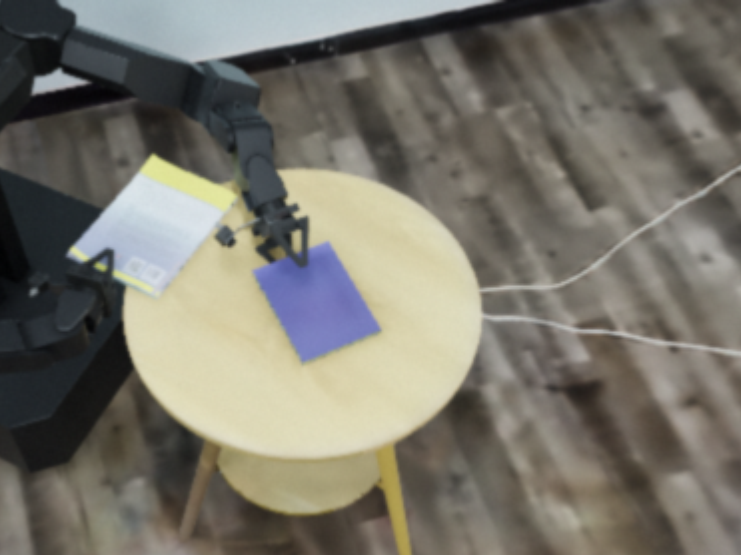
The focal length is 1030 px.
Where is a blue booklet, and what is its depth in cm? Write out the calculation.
Pixel: (310, 320)
Edge pixels: (277, 322), (352, 281)
Size in the image = sqrt((352 - 277)**2 + (322 - 281)**2) = 85 px
Physical size ~ 15.1 cm
Depth = focal length * physical size / size in the image = 1030 * 15.1 / 85 = 183.0 cm
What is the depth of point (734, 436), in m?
2.441
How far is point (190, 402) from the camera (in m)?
1.643
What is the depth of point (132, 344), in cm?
170.0
